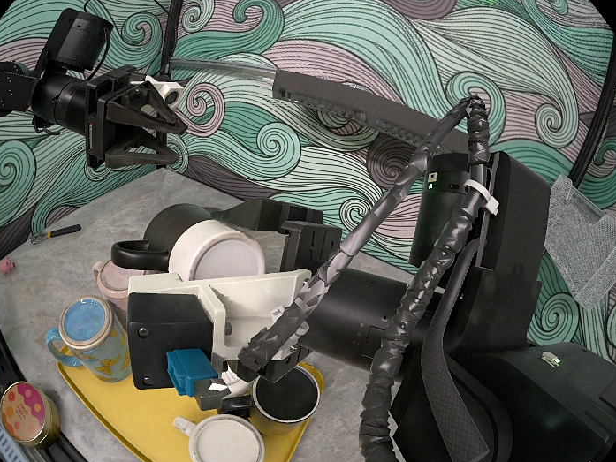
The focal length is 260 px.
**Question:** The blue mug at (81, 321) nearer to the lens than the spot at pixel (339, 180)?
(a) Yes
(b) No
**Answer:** a

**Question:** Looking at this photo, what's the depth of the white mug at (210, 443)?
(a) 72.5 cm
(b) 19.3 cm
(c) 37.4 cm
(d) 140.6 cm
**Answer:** b

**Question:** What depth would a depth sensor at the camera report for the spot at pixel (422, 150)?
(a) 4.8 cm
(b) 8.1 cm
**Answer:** b

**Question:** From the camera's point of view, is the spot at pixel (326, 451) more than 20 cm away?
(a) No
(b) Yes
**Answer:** b

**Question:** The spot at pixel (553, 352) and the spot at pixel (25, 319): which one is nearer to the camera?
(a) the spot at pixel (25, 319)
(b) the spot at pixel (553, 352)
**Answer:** b

